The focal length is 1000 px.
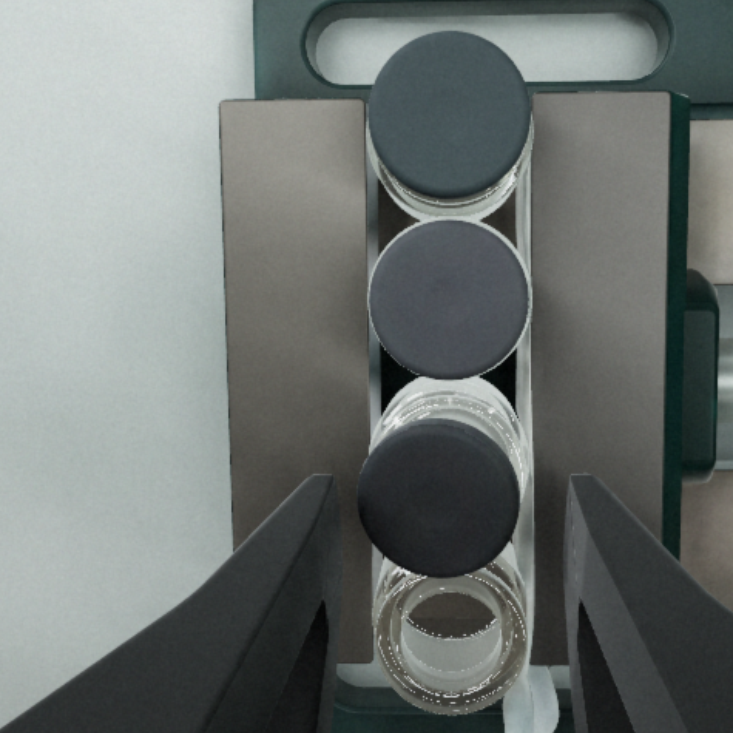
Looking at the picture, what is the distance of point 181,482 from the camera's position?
0.602ft

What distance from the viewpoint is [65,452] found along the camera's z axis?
18.5cm

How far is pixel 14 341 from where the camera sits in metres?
0.184

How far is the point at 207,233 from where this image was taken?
0.179 meters

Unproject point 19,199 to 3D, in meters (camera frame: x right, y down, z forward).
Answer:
(-0.061, -0.029, 0.182)

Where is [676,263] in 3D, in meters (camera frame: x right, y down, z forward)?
(0.041, -0.014, 0.130)

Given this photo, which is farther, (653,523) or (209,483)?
(209,483)

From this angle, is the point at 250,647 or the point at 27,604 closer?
the point at 250,647

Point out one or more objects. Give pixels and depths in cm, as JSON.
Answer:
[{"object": "black rubber stopper", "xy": [466, 486], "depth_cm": 11.1}]

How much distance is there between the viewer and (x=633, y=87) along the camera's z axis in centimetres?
16.1

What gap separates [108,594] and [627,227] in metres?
0.117

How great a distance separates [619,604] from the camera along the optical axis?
8.1cm

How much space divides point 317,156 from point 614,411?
5.2 cm

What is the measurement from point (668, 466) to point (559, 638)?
0.028 meters

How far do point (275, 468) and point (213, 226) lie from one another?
0.195ft

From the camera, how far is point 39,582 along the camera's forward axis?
0.188 metres

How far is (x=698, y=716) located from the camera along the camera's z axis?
62 mm

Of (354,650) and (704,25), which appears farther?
(704,25)
